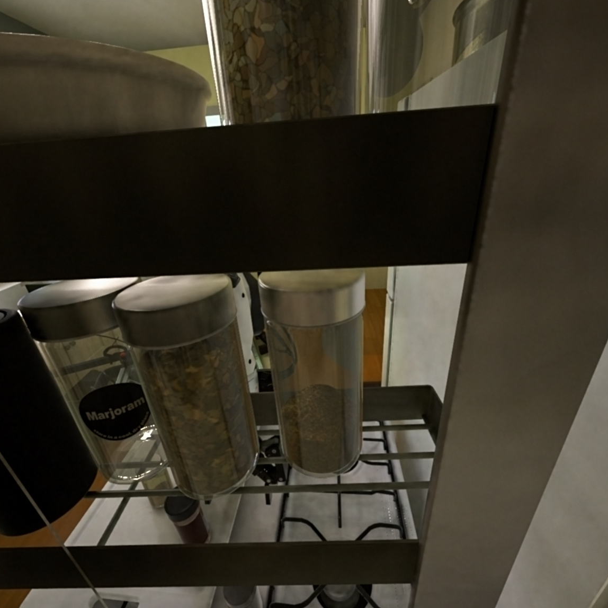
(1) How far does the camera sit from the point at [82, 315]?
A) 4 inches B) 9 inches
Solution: A) 4 inches
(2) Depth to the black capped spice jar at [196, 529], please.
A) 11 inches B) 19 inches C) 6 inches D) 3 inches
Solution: B) 19 inches
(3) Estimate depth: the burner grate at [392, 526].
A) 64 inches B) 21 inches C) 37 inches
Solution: B) 21 inches
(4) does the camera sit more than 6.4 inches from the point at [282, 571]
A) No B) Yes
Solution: A) No
